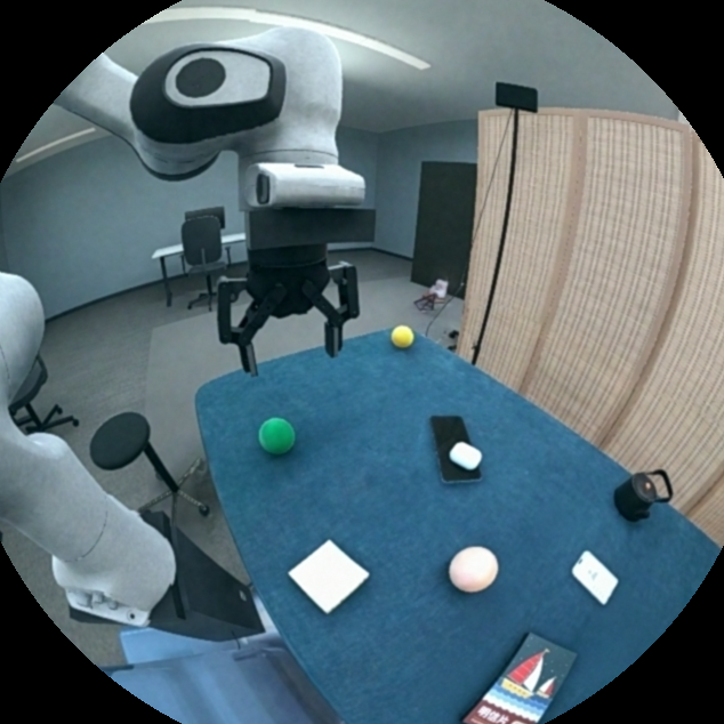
In this picture, how far from the camera is the green ball at (283, 436), in inches? Tell me briefly.
17.3 inches, roughly.

Which is closest to the camera between the black phone at (441, 426) and the pink ball at (469, 568)? Tell me briefly.
The pink ball sits closer.

I'm wondering how far the pink ball at (469, 568) is from the black kettle at (629, 503). Give it in inches. Tell me briefly.
I'd say 14.9 inches.

Which of these two is further from the camera: the black tripod stand at (530, 102), the white earbud case at (460, 450)? Tell me briefly.
The black tripod stand lies farther out.

Which of the stool at (117, 433) and the black kettle at (629, 503) is at the front, depth-wise? Tell me briefly.
The black kettle, by the look of it.

How much farther off is the point at (326, 338) than the point at (304, 109), in inches? Tell me briefly.
Looks like 6.8 inches.

Say whether the point at (294, 58) sits closer to the lens than the point at (630, 432) does.
Yep.

